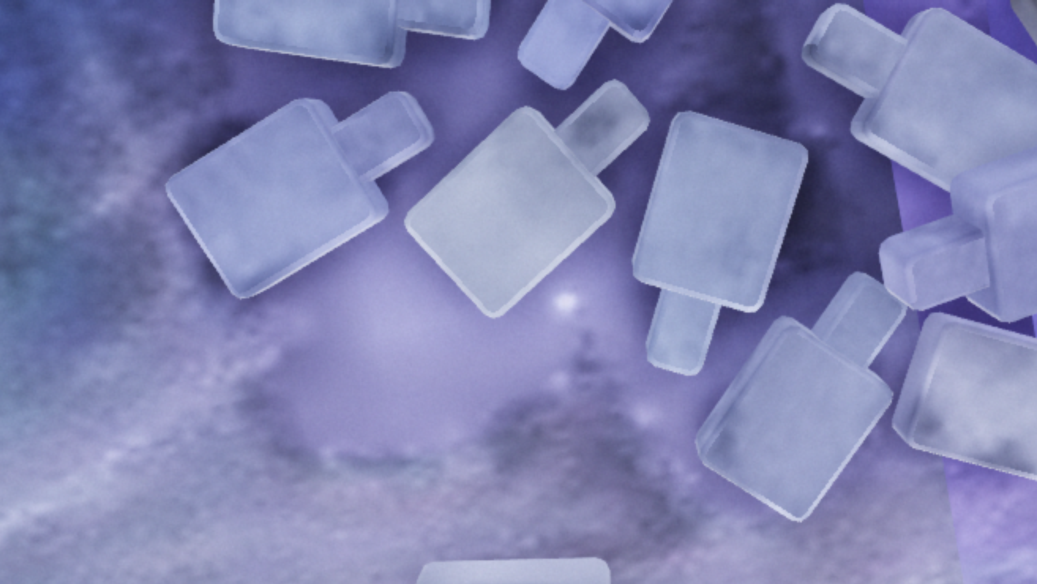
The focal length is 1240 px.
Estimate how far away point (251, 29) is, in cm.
14.8
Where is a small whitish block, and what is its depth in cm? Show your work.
Position in the image: (919, 109)
Edge pixels: (889, 157), (968, 24)
Size in the image = √((968 - 889)² + (157 - 24)²) = 155 px
Physical size ≈ 1.8 cm
Distance from the camera = focal length × physical size / size in the image = 1240 × 1.8 / 155 = 14.4 cm
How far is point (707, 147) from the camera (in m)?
0.15
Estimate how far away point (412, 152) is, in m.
0.15
